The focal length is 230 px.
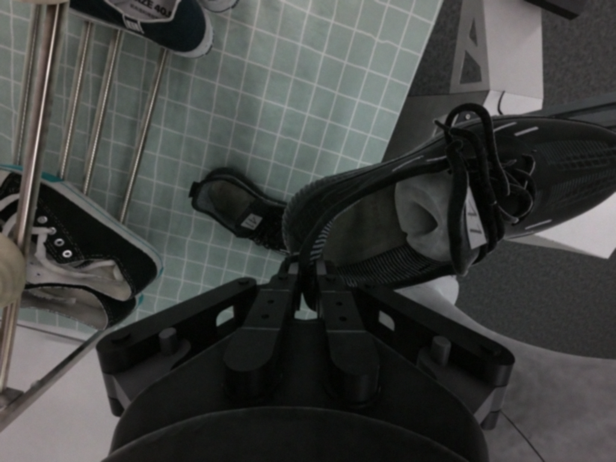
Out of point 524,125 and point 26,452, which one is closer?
point 524,125

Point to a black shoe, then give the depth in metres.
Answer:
(459, 173), 0.104 metres

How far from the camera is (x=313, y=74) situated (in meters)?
0.393

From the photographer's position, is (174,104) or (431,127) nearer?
(174,104)

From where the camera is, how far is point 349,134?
0.422 m

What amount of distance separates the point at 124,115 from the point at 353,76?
1.305 ft

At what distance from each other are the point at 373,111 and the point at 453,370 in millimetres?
430

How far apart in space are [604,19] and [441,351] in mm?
1881

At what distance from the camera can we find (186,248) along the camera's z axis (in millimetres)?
465

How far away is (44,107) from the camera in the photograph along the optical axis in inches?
8.01

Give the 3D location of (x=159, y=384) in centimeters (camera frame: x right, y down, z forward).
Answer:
(-3.7, 3.9, 5.9)

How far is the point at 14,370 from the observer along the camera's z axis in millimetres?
547

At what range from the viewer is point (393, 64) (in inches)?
15.50

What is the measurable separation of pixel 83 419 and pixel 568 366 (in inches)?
37.69

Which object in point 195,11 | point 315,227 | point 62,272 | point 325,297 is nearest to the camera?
point 325,297

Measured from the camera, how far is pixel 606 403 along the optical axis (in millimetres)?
154

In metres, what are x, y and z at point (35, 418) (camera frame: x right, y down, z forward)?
(-0.687, 0.475, 0.588)

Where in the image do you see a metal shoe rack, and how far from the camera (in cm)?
[33,165], 21.5 cm

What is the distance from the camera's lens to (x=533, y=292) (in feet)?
4.613
